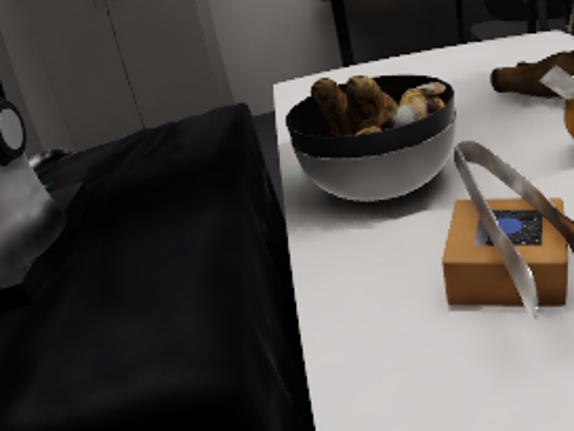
From the camera's viewpoint, the farther of the spot at pixel (177,413) and the spot at pixel (318,238) is the spot at pixel (318,238).
The spot at pixel (545,314) appears at a camera distance of 0.340 m.
Of the pair the spot at pixel (486,240) and the spot at pixel (429,146), the one farther out is the spot at pixel (429,146).
Out of the spot at pixel (541,87) and the spot at pixel (335,165), the one further from the camera is the spot at pixel (541,87).
Going straight from the spot at pixel (429,146) to the spot at pixel (335,165) covers 0.088 m.
The straight-line distance between the spot at pixel (177,413) and the spot at pixel (318,238) is 0.239 m.
